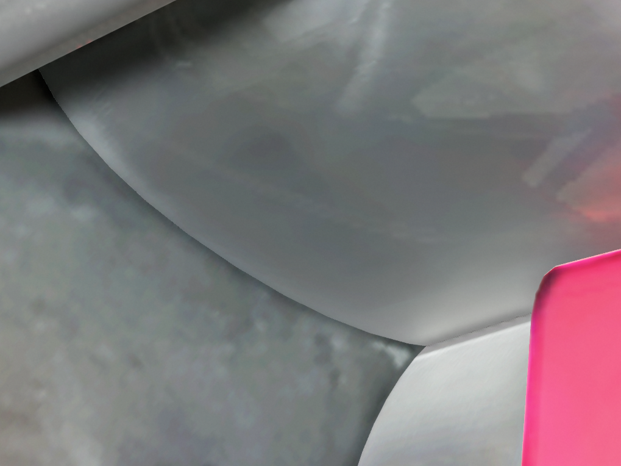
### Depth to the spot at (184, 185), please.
44.8 cm

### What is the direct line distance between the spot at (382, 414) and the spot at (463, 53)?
11.8 cm

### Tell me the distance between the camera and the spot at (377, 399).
47.6 cm

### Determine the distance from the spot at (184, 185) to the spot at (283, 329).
3.7 cm

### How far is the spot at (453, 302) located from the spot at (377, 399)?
3.6 cm

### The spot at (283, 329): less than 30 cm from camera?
nope

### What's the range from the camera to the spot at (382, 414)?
47.2 cm

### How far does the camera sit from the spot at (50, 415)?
44.8 cm

